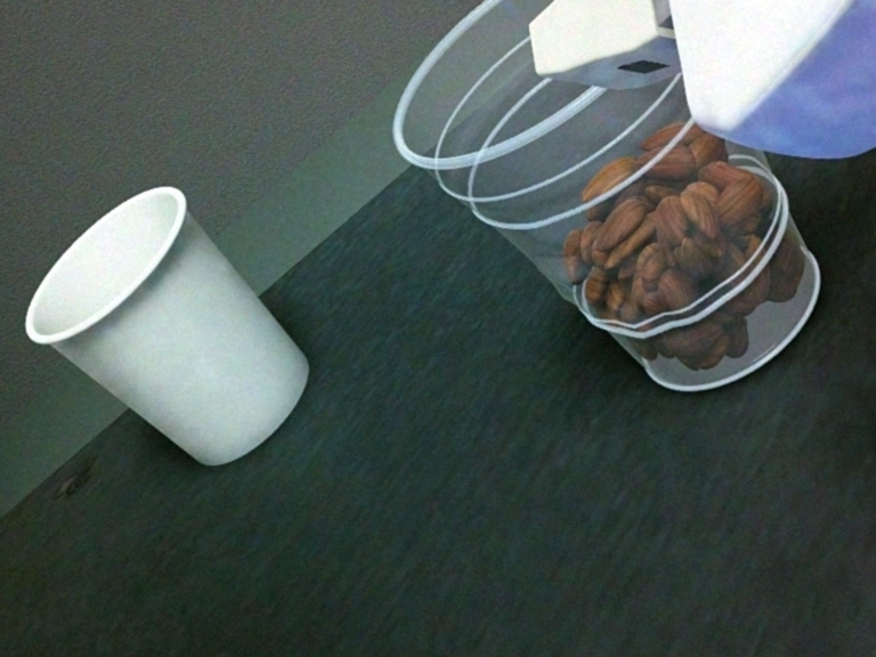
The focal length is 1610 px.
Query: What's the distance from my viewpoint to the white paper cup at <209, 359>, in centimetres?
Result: roughly 63.5 centimetres
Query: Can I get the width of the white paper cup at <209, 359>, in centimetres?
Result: roughly 6.9 centimetres
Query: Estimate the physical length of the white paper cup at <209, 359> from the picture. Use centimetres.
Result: roughly 11.7 centimetres
